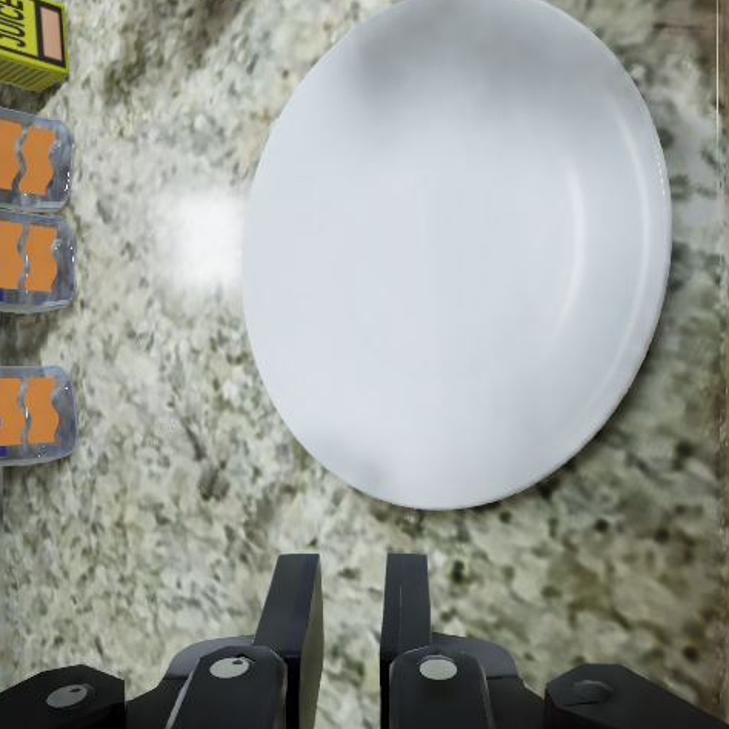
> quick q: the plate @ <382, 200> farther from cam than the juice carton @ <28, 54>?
No
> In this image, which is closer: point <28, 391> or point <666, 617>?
point <666, 617>
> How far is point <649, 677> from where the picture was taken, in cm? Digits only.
32
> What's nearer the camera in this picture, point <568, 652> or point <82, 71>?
point <568, 652>
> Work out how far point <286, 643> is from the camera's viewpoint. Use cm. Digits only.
12
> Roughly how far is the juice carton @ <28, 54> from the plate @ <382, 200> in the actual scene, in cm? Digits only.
29
